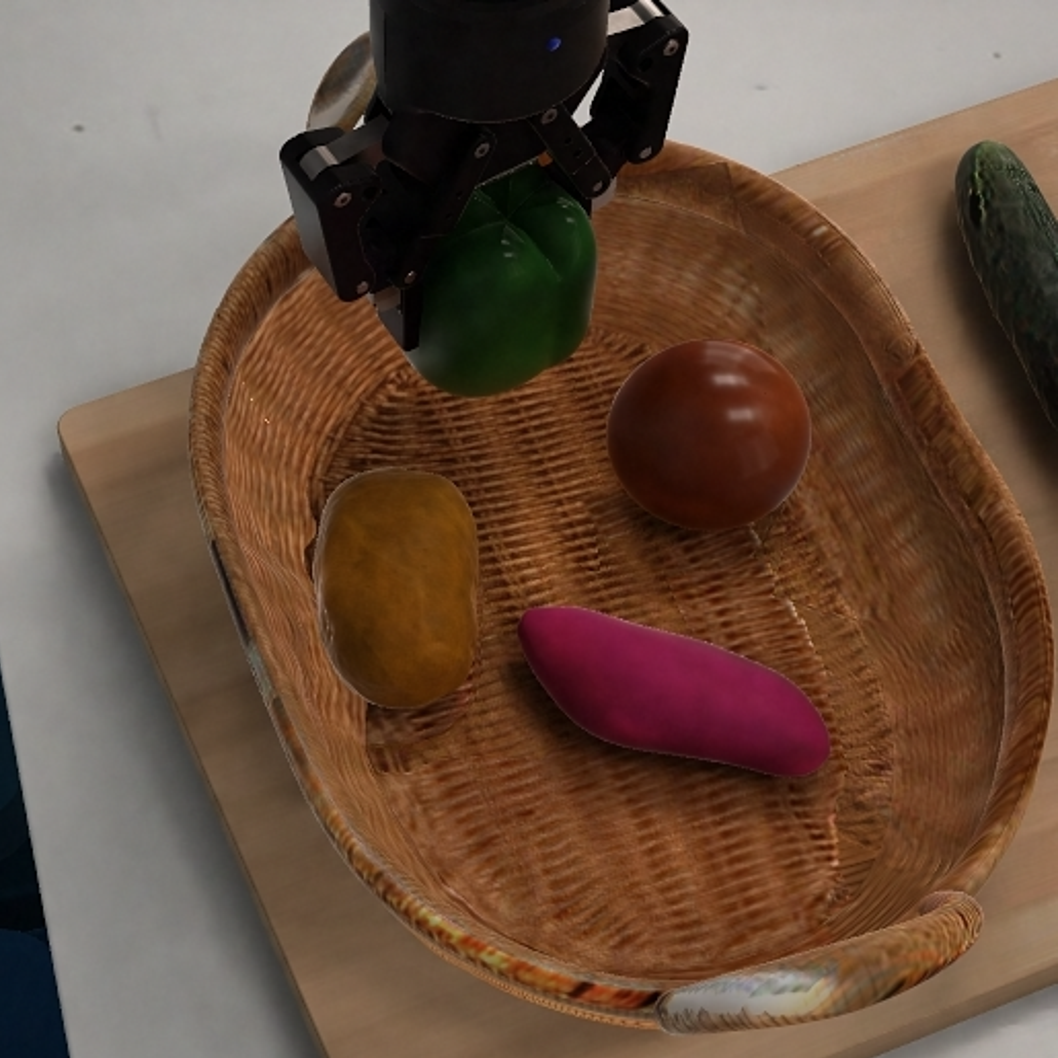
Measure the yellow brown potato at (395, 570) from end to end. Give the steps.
Physical size ≈ 8.8 cm
Edges: (395, 466), (395, 708)
Apparent size = 708 - 466 = 242 px
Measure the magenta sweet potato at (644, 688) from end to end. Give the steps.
Physical size ≈ 10.9 cm
Edges: (524, 655), (829, 739)
Apparent size = √((829 - 524)² + (739 - 655)²) = 316 px
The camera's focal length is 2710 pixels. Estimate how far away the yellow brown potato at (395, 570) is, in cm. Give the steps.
Depth = focal length · physical size / apparent size = 2710 · 8.8 / 242 = 98.5 cm
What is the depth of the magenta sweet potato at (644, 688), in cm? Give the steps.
Depth = focal length · physical size / apparent size = 2710 · 10.9 / 316 = 93.5 cm
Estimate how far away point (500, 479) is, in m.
1.015
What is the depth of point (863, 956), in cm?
78.3
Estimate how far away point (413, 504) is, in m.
0.949
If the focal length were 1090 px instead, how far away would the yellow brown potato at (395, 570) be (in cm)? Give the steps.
Depth = focal length · physical size / apparent size = 1090 · 8.8 / 242 = 39.6 cm
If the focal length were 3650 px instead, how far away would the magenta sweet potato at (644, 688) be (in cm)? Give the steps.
Depth = focal length · physical size / apparent size = 3650 · 10.9 / 316 = 125.9 cm
